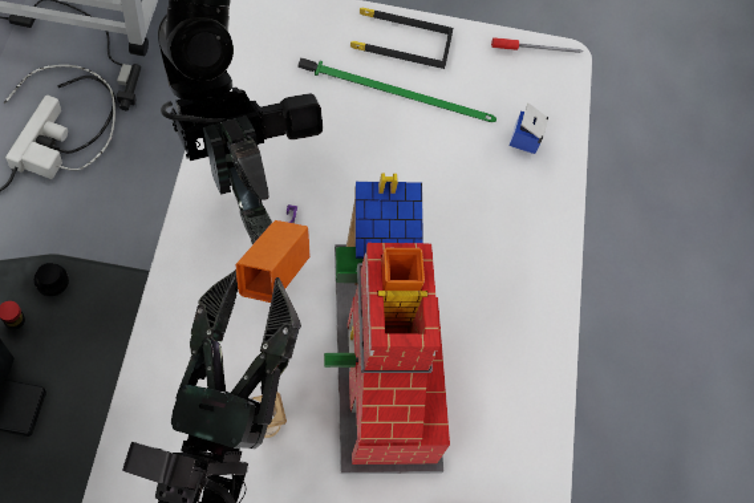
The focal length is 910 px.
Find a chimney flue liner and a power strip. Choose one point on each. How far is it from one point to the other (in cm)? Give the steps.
Chimney flue liner: pixel (276, 244), depth ≈ 93.2 cm
Power strip: pixel (33, 153), depth ≈ 214.2 cm
Gap in the image plane ≈ 70.4 cm
Depth gap = 214.2 - 93.2 = 121.0 cm
Distance = sqrt(gap in the image plane^2 + depth gap^2) = sqrt(70.4^2 + 121.0^2) = 140.0 cm
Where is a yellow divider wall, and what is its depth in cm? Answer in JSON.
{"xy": [397, 303], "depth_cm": 98.9}
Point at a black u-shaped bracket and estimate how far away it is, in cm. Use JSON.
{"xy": [405, 55], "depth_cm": 143.1}
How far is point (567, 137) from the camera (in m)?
1.402
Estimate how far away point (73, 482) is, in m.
1.565
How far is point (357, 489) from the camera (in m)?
1.134
